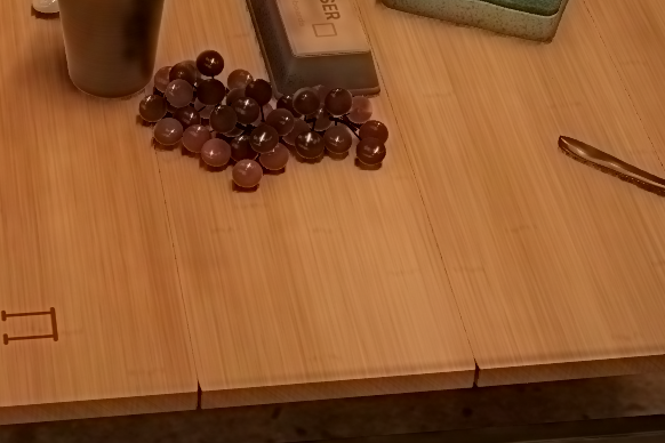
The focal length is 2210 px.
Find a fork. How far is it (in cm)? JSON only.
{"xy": [566, 145], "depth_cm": 129.9}
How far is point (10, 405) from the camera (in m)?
1.12
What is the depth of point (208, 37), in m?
1.38
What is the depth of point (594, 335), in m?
1.18
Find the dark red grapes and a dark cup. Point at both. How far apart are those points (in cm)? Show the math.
Dark red grapes: at (183, 86), depth ≈ 129.1 cm
Dark cup: at (102, 13), depth ≈ 127.5 cm
Offset across the image ≈ 6.3 cm
Depth offset = 129.1 - 127.5 = 1.6 cm
Distance = √(offset across the image² + depth offset²) = √(6.3² + 1.6²) = 6.5 cm
